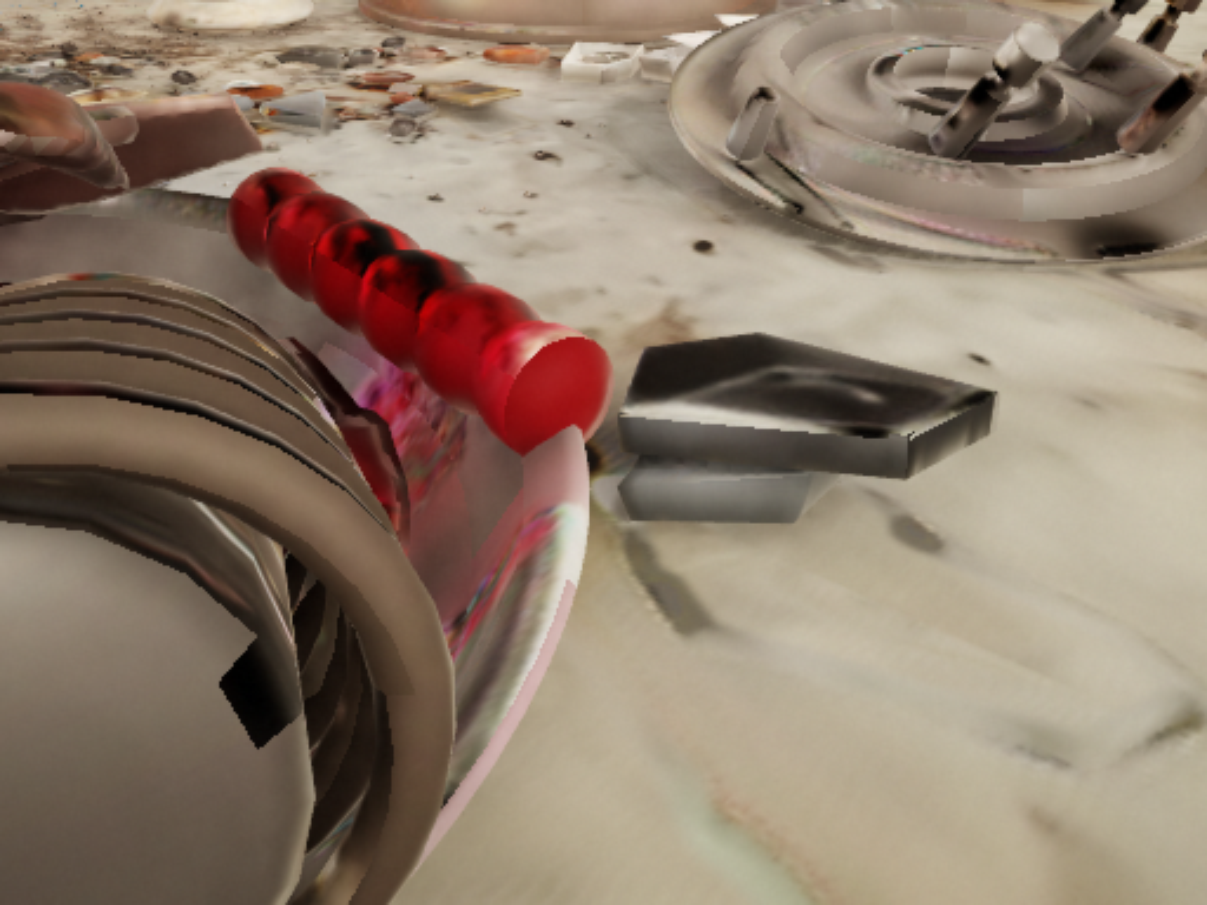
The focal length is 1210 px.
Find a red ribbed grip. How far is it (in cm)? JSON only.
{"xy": [394, 291], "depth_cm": 17.4}
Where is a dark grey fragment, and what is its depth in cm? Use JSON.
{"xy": [727, 458], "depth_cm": 18.5}
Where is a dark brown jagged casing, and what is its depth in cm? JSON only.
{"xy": [83, 147], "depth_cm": 14.2}
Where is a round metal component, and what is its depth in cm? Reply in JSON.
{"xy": [1165, 24], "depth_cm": 39.3}
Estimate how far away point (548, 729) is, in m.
0.15
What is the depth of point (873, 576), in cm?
18.3
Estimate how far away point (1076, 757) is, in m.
0.15
